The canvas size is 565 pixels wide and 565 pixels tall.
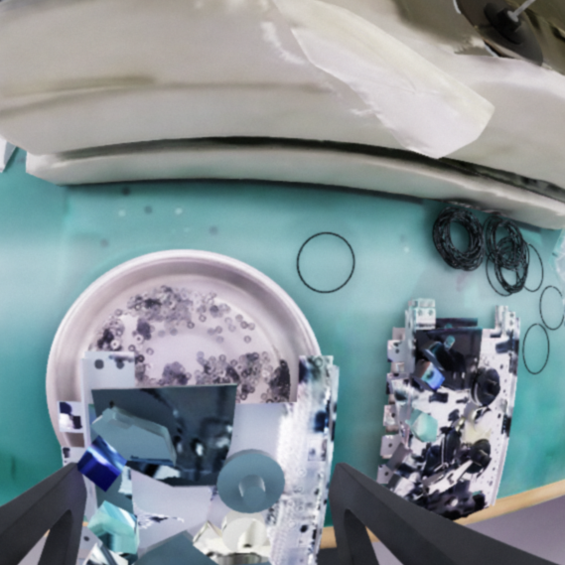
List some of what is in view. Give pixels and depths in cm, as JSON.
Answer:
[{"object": "flywheel", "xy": [492, 41], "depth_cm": 9.2}, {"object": "metal dish", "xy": [97, 300], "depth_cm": 15.4}]

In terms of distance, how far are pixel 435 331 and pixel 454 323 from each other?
0.034 metres

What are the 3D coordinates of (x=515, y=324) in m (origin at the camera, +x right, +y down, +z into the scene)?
(0.140, 0.018, 0.191)

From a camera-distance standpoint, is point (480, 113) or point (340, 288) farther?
point (340, 288)

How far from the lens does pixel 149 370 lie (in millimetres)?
170

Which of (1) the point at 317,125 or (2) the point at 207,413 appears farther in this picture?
(1) the point at 317,125

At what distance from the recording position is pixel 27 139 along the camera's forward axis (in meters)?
0.108

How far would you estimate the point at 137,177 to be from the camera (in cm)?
17.3

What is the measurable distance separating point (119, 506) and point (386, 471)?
0.134 meters

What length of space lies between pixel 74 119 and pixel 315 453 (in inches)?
5.43

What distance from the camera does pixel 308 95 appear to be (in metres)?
0.109

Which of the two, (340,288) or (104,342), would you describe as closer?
(104,342)

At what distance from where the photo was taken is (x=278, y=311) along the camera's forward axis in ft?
0.563

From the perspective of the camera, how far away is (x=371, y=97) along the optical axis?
7.7 cm

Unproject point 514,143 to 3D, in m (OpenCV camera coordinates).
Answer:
(0.097, -0.060, 0.127)

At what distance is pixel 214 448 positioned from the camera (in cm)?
10.2

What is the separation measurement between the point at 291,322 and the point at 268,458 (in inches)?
2.94

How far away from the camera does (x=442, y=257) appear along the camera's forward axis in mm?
207
